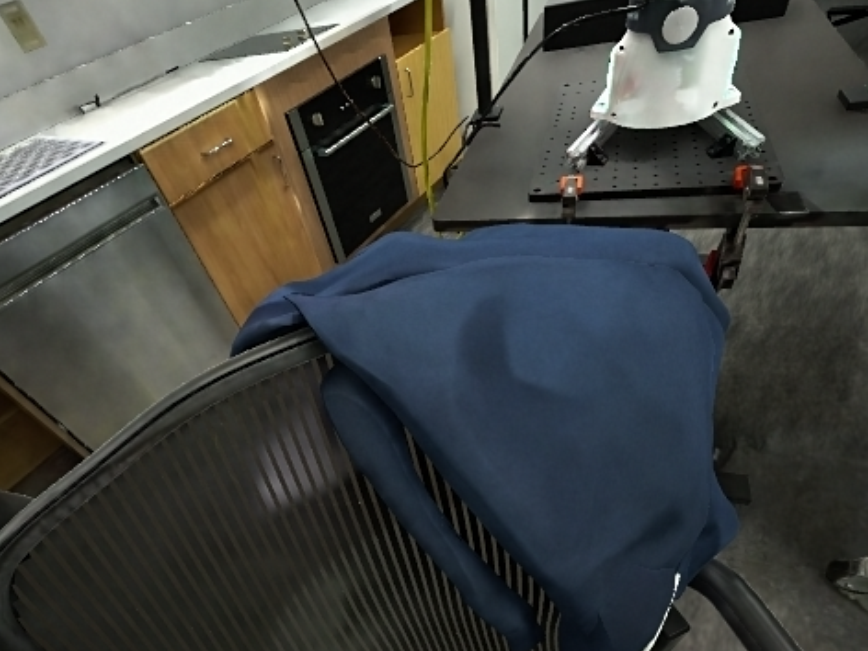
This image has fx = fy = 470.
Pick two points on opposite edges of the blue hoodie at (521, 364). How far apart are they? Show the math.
Actual size ≈ 37.2 cm
Endpoints: (395, 231), (708, 562)
Size in pixels = √((708 - 395)² + (562 - 231)²) = 456 px
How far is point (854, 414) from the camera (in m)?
1.232
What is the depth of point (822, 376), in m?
1.329
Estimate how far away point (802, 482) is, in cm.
114.4
